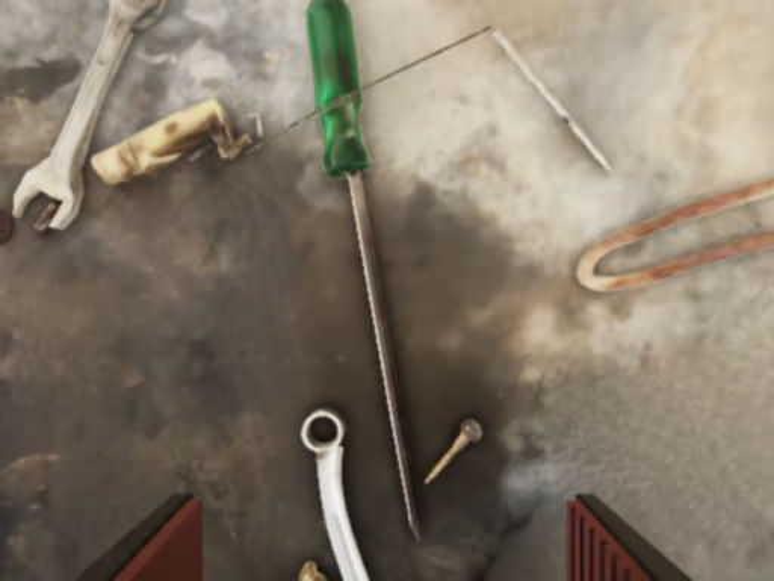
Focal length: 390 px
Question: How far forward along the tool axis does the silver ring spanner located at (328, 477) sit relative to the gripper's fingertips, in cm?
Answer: 12.5 cm

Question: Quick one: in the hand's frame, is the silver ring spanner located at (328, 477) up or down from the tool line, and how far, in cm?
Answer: down: 5.1 cm

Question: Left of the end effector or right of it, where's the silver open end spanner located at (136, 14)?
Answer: left

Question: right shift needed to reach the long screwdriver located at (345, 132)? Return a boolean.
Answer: false

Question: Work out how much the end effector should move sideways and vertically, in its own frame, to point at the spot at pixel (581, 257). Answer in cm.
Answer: right: 12.4 cm; up: 8.1 cm

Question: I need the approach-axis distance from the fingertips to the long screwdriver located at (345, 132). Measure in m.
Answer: 0.123 m

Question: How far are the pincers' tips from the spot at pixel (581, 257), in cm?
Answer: 20.4 cm

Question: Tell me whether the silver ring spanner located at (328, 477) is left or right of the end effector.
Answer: left

